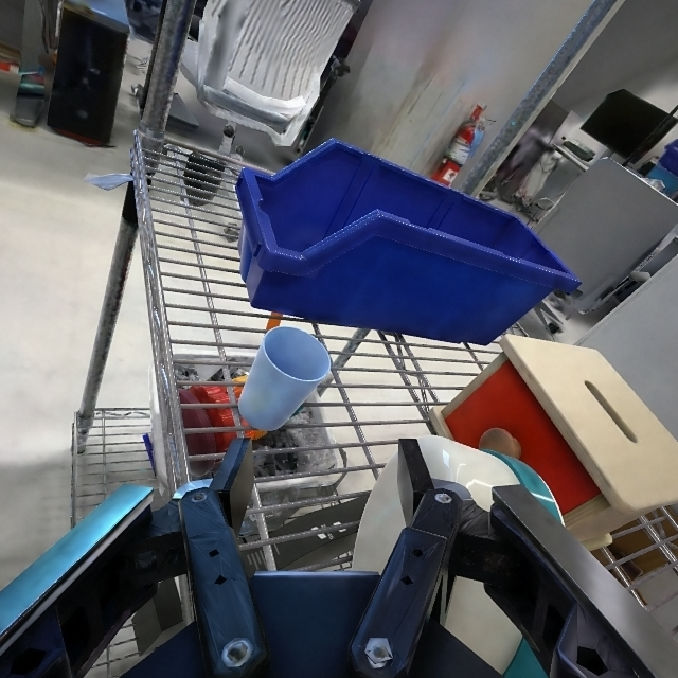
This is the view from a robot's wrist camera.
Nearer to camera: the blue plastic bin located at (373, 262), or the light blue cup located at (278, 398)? the light blue cup
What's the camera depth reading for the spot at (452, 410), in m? 0.406 meters
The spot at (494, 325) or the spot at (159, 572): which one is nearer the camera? the spot at (159, 572)
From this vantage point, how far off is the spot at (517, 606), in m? 0.121 meters
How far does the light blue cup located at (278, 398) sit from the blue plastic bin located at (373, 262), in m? 0.161 meters
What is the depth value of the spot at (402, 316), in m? 0.467 meters
